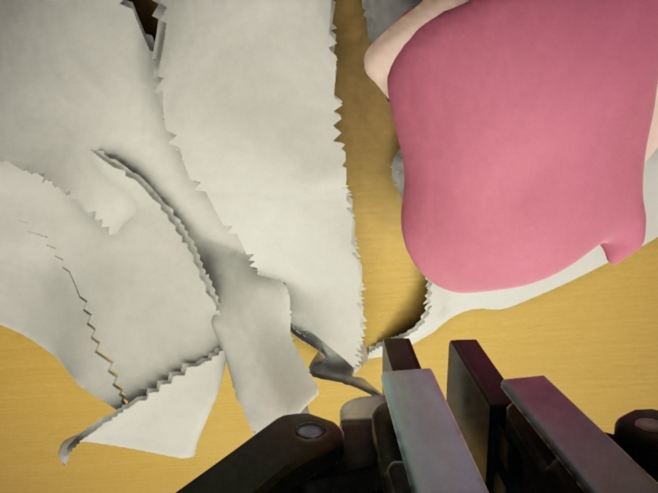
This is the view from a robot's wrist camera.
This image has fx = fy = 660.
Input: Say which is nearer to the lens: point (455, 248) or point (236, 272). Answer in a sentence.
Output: Looking at point (455, 248) and point (236, 272), what sits nearer the lens is point (455, 248).
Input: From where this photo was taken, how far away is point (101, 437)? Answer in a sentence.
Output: The depth of point (101, 437) is 14.1 inches.
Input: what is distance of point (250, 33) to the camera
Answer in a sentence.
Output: In this image, the depth of point (250, 33) is roughly 10.6 inches.
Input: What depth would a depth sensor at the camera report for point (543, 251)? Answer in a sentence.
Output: The camera sees point (543, 251) at a depth of 10.4 inches.
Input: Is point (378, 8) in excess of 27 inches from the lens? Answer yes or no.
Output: No
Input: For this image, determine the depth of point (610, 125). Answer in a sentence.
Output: From the viewpoint of this photo, point (610, 125) is 9.6 inches away.
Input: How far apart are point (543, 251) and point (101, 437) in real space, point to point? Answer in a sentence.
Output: distance from point (543, 251) to point (101, 437) is roughly 9.9 inches
